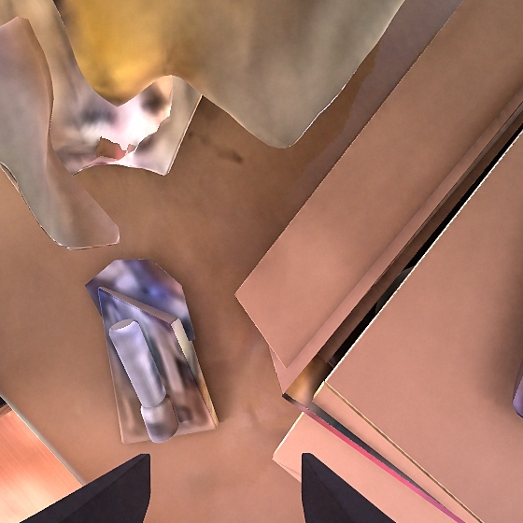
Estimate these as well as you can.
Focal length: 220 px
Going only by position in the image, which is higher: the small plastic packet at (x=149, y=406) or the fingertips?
the small plastic packet at (x=149, y=406)
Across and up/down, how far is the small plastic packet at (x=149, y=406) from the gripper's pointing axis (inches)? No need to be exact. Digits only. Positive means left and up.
3, -2
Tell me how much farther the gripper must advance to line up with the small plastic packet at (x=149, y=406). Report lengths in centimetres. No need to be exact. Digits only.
12
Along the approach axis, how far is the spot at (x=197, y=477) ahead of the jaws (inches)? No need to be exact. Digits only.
7
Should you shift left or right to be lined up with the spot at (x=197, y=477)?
left
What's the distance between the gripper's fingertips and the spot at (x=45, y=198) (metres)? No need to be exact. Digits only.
0.11
